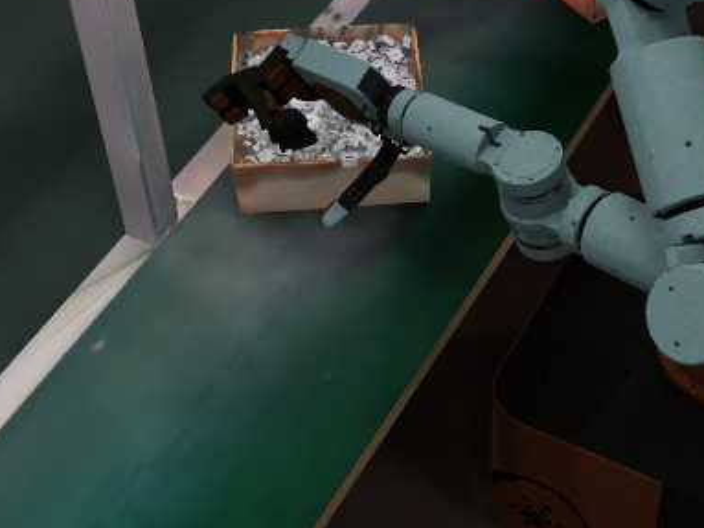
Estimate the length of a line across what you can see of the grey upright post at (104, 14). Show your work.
True size ~ 5.5 cm
Endpoints: (75, 21), (135, 8)
Size in pixels = sqrt((135 - 75)**2 + (21 - 8)**2) = 61 px
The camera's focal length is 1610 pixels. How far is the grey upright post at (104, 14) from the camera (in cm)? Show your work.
Depth = focal length * true size / size in pixels = 1610 * 5.5 / 61 = 145.2 cm
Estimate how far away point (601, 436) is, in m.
2.055
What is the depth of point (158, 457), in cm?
147.3
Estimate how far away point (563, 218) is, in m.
1.356
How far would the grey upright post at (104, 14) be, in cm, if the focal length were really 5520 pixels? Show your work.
Depth = focal length * true size / size in pixels = 5520 * 5.5 / 61 = 497.7 cm
